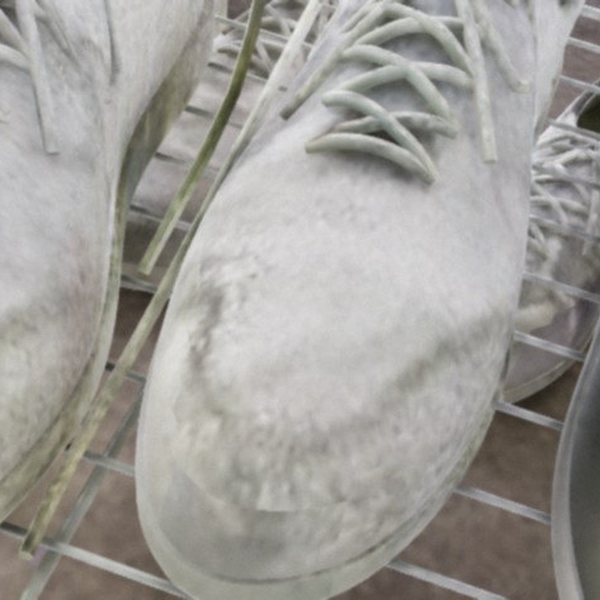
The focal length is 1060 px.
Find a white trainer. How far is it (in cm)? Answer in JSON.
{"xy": [308, 388], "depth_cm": 24.6}
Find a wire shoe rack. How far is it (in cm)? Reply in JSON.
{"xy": [91, 490], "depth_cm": 28.6}
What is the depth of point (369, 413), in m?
0.25
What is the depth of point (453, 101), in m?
0.29
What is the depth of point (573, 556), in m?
0.27
